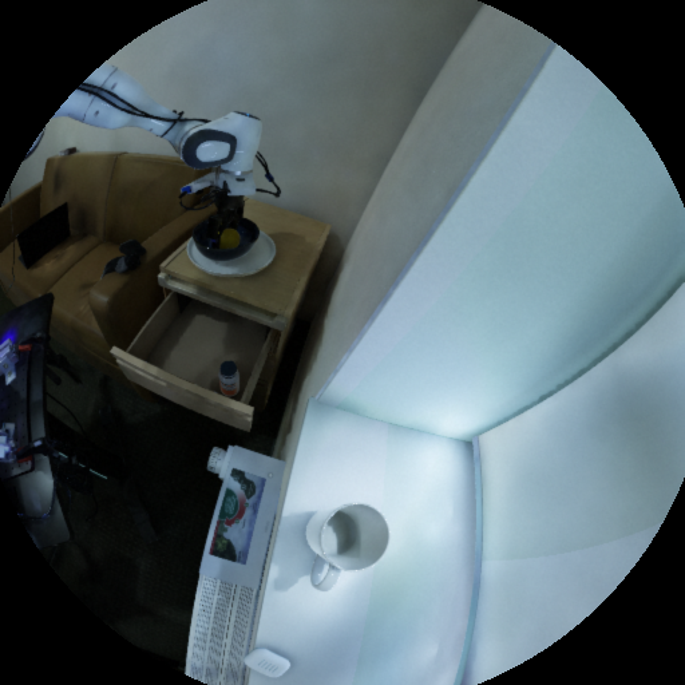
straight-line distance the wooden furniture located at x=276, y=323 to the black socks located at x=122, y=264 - 48.5 cm
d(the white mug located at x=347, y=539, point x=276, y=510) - 20.0 cm
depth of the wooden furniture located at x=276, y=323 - 60.3 cm
